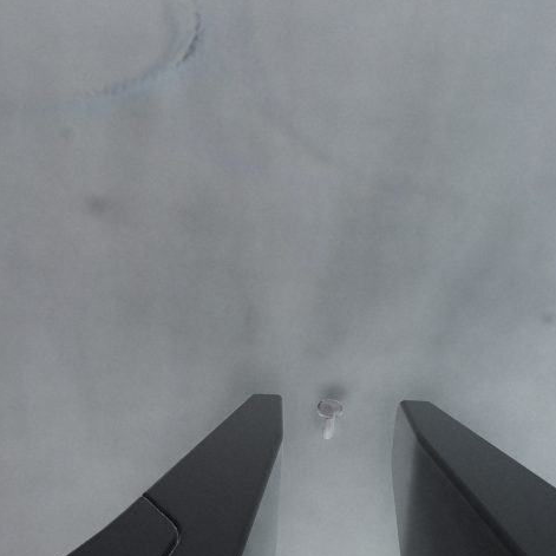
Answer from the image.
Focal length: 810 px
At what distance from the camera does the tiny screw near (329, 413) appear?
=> Close to 113 millimeters.
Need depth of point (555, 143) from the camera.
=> Somewhere near 103 millimeters.
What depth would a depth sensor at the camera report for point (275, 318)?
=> The camera is 112 millimeters from point (275, 318).
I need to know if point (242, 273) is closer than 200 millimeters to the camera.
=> yep
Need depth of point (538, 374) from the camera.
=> Somewhere near 115 millimeters.
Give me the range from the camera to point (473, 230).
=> Estimated at 108 millimeters.
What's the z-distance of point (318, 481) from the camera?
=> Around 122 millimeters.
